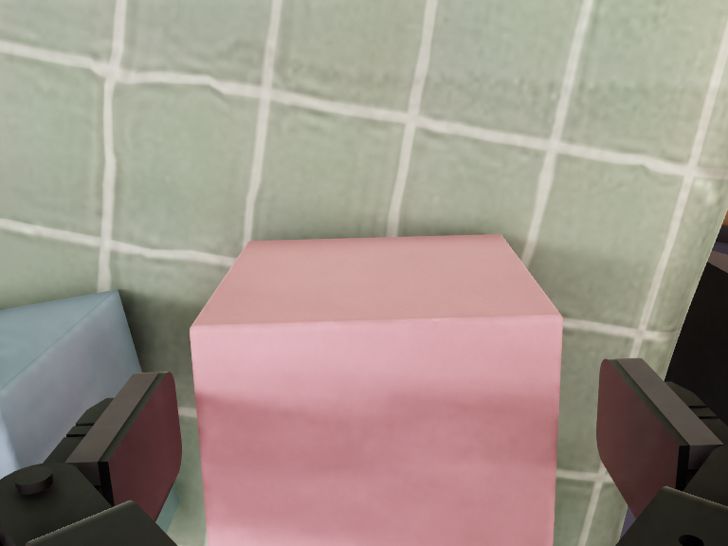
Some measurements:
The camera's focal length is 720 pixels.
Tell me the distance from the viewpoint to the surface at [387, 123]. -> 190mm.
Using depth, how far is the surface at [628, 285] from the surface at [77, 535]? -> 163mm.
Could you tell me how far apart the surface at [387, 123] and the surface at [216, 399] really are? -> 90mm.
Which has the larger depth value, the surface at [98, 483] or the surface at [628, 285]? -> The surface at [628, 285].
Is the surface at [580, 45] nearer to the point the photo was taken from than the surface at [77, 535]? -> No.
I'm trying to tell which is farther from the camera, the surface at [4, 306] or the surface at [216, 399]. -> The surface at [4, 306].
distance from the surface at [4, 306] to the surface at [98, 483]? -> 117mm.
